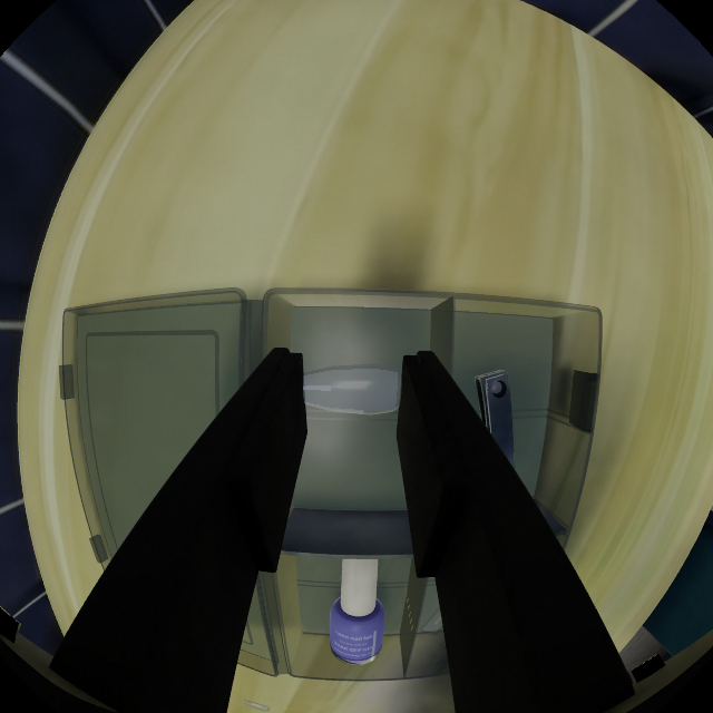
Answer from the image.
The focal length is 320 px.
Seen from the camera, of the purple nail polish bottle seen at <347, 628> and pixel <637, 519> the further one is pixel <637, 519>.
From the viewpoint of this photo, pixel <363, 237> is 0.136 m away.
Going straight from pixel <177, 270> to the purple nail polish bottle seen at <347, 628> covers 0.193 m.
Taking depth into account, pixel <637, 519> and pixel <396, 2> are 0.406 m apart.
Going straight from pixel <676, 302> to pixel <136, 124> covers 0.373 m.
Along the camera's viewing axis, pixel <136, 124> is 0.133 m out.
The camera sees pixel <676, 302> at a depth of 0.136 m.
